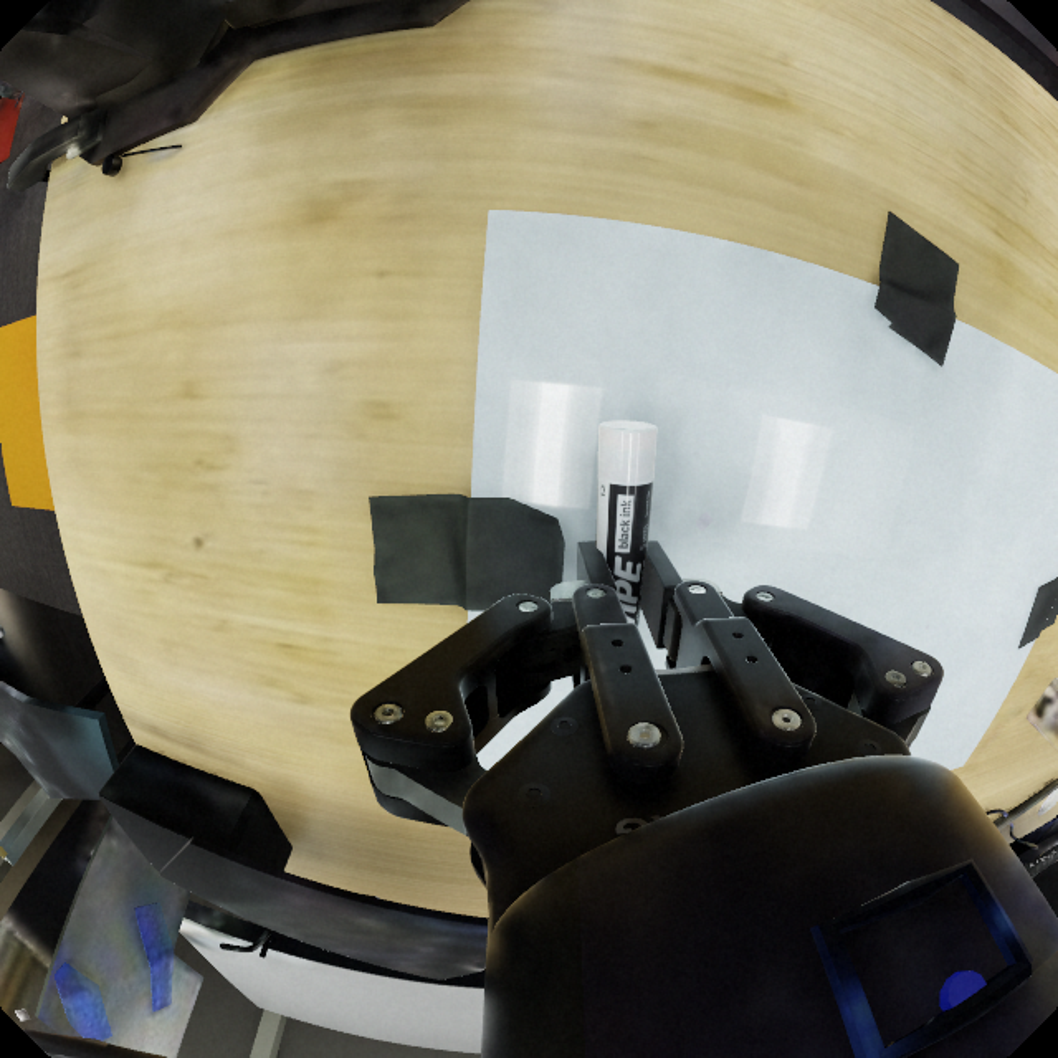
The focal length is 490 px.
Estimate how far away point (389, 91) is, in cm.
12.8
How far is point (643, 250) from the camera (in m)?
0.149
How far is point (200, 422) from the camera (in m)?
0.176
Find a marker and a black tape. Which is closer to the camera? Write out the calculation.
Marker: at (632, 485), depth ≈ 14.6 cm
Black tape: at (493, 539), depth ≈ 18.7 cm
Comparison: 14.6 < 18.7
Closer: marker
